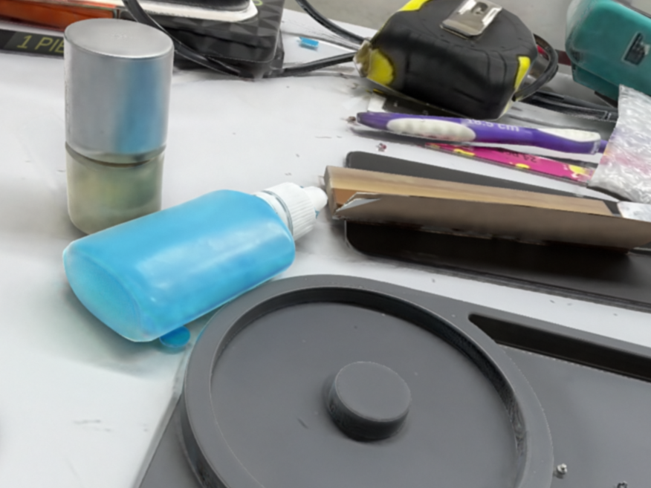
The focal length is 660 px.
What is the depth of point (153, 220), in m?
0.176
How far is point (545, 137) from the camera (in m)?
0.296
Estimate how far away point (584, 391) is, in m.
0.177
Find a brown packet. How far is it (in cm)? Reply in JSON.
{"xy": [375, 187], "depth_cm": 23.4}
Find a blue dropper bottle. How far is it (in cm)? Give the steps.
Position in the image: (232, 246)
Edges: (81, 302), (285, 225)
Size in the image = √((285 - 81)² + (302 - 225)²) = 218 px
True size ≈ 5.7 cm
Distance from the camera = focal length · true size / size in the image = 660 · 5.7 / 218 = 17.3 cm
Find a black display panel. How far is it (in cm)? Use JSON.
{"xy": [573, 271], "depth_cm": 22.4}
